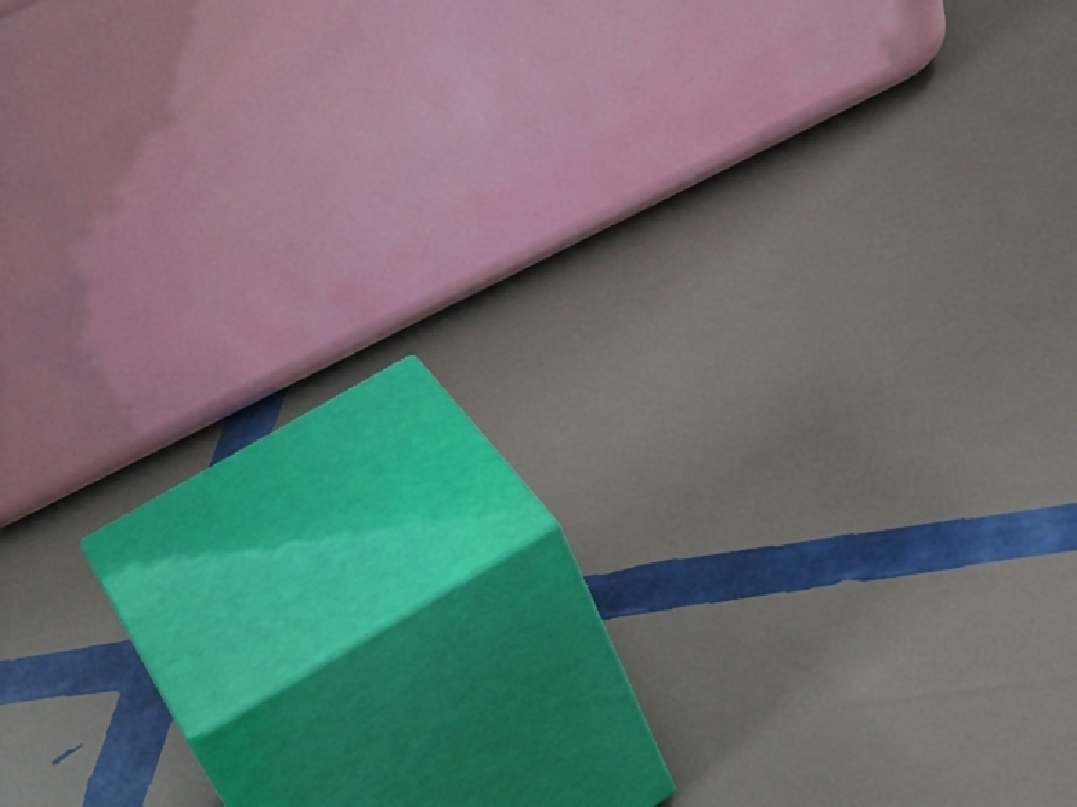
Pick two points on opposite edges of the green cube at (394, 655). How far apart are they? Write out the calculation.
Physical span ≈ 5.0 cm
Edge pixels: (199, 762), (573, 558)
Apparent span = √((573 - 199)² + (762 - 558)²) = 426 px
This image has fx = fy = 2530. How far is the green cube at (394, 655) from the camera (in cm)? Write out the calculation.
Distance from the camera = focal length · physical span / apparent span = 2530 · 5.0 / 426 = 29.7 cm
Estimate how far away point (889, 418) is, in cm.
37.9
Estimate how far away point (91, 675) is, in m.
0.386
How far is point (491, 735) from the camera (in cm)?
31.2
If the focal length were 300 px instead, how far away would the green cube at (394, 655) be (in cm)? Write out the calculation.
Distance from the camera = focal length · physical span / apparent span = 300 · 5.0 / 426 = 3.5 cm
